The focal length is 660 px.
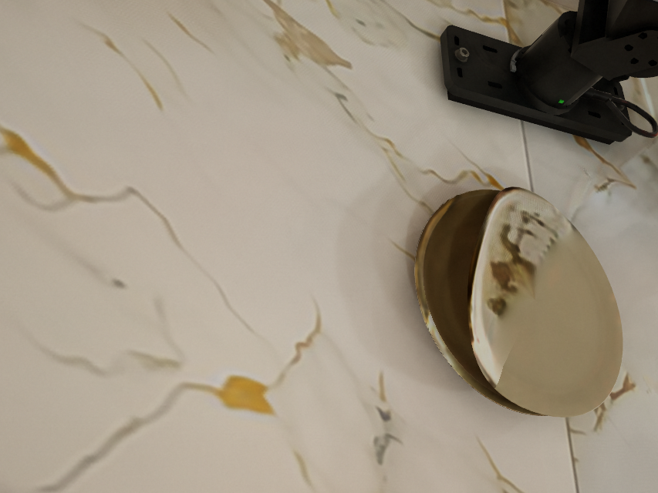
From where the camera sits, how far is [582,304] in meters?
0.47

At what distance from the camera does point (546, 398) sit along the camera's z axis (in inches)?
16.65

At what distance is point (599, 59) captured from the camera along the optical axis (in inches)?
20.30

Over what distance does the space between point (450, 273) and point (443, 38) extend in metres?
0.22

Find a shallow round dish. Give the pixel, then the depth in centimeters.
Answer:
[565,350], 44.7 centimeters

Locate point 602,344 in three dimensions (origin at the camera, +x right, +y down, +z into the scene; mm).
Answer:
(192, 69, 462)

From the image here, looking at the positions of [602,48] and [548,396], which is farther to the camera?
[602,48]

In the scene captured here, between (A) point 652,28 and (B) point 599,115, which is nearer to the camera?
(A) point 652,28

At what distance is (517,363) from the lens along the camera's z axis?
42.8cm

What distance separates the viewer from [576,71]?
1.781ft

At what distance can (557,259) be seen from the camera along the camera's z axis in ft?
1.56

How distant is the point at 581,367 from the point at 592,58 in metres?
0.24

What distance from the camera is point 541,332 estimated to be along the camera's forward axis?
0.45 metres

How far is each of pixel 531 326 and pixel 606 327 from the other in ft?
0.22

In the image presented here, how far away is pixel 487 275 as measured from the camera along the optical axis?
445mm

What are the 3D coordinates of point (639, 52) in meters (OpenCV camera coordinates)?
(0.237, -0.147, 0.500)

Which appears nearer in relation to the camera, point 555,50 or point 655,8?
point 655,8

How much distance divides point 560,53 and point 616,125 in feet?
0.39
